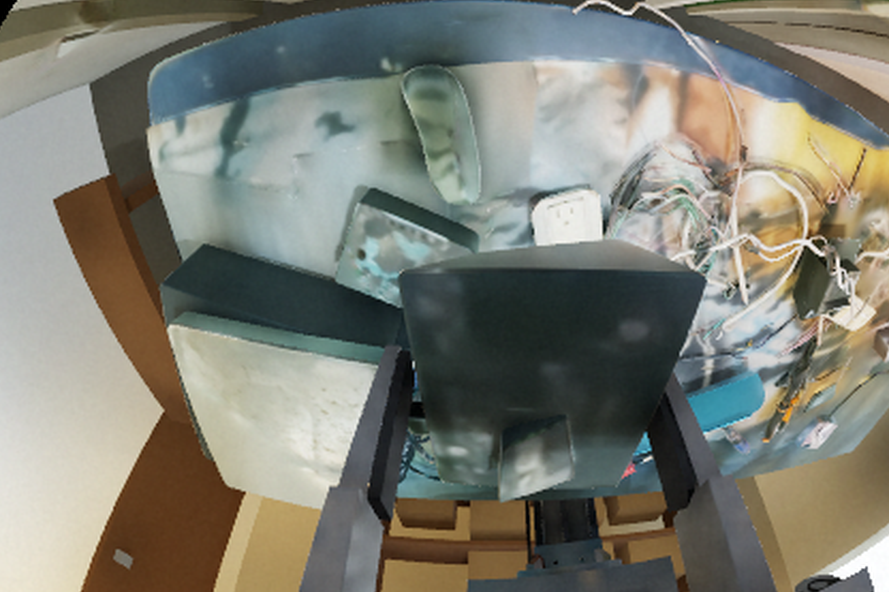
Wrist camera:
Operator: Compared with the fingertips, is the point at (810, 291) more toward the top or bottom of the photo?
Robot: top
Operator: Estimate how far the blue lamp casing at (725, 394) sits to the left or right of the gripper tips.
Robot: right: 11 in
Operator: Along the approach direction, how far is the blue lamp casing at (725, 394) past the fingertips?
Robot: 8 in
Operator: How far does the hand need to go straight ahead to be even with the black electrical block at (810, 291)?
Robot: 8 in
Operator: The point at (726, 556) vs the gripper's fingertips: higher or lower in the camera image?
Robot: lower
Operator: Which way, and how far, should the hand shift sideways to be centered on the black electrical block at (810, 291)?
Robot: right: 14 in
